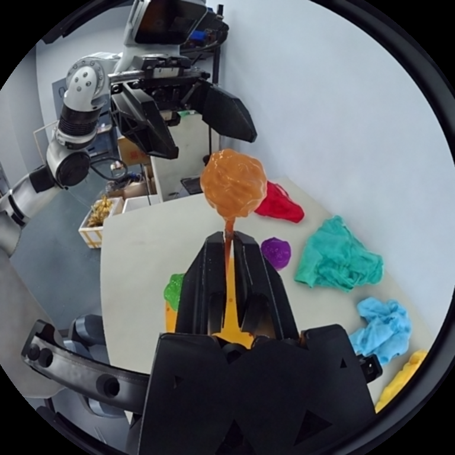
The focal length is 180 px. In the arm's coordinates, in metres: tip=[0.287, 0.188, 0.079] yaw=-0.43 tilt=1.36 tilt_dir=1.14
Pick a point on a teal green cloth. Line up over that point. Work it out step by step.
Teal green cloth: at (330, 262)
Where the gripper would land: (221, 300)
Gap right in the image ~ 0.282 m
Gap up in the image ~ 0.152 m
Image right, in the arm's axes = (cos(yaw), sin(yaw)) = (cos(-0.43), sin(-0.43)) = (0.909, -0.417)
Image up, in the arm's axes = (-sin(yaw), cos(yaw)) = (0.417, 0.909)
Move = gap right * image right + gap up * image up = 0.282 * (0.909, -0.417) + 0.152 * (0.417, 0.909) = (0.320, 0.021) m
Goal = tip + move = (0.287, 0.188) + (0.320, 0.021) = (0.607, 0.209) m
Length of the move = sqrt(0.320**2 + 0.021**2) = 0.321 m
Lined up before moving (within 0.02 m)? 0.321 >= 0.02, so no
